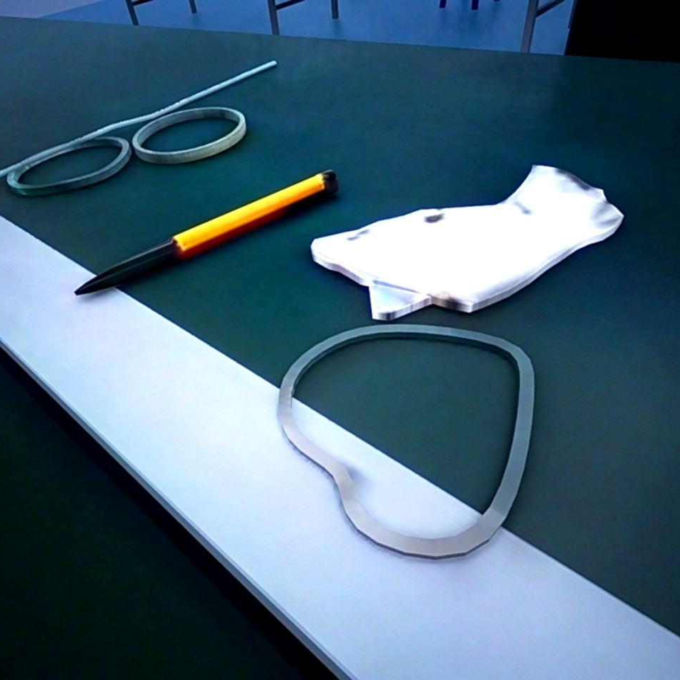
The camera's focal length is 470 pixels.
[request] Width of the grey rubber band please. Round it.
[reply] Roughly 3 inches.
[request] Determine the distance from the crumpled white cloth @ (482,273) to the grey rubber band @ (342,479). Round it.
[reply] That's roughly 4 inches.
